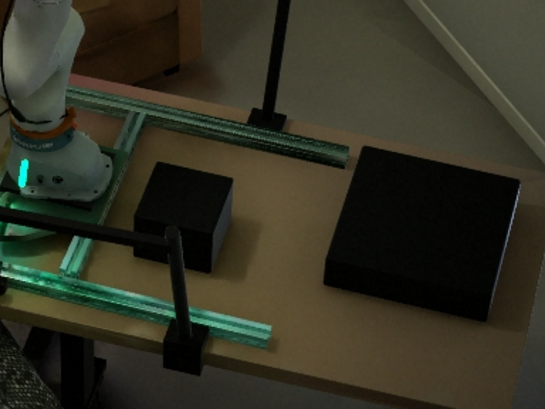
Question: How far from the camera would you say the flat black box at x=443, y=260 is?
A: 7.1 m
B: 11.1 m
C: 4.5 m
Answer: C

Question: What's the range from the camera to the spot at x=17, y=203?
A: 2.5 m
B: 4.6 m
Answer: B

Question: Checking: how far is the spot at x=399, y=226 from my camera right now?
A: 2.2 m
B: 1.1 m
C: 9.2 m
D: 4.5 m
Answer: D

Question: What is the depth value of the spot at x=78, y=0?
A: 11.4 m
B: 8.0 m
C: 3.9 m
D: 5.6 m
Answer: D

Question: Where along the depth axis is the spot at x=318, y=172, counting from the camera?
A: 24.6 m
B: 8.2 m
C: 14.2 m
D: 4.7 m
Answer: D

Question: What's the z-distance of the spot at x=44, y=172 from the camera?
A: 2.7 m
B: 4.5 m
Answer: B

Question: Checking: how far is the spot at x=17, y=203 from the flat black box at x=443, y=260?
A: 1.9 m
B: 8.8 m
C: 4.1 m
D: 0.9 m
Answer: D

Question: please estimate depth for the spot at x=352, y=375
A: 2.4 m
B: 4.4 m
C: 8.0 m
Answer: B

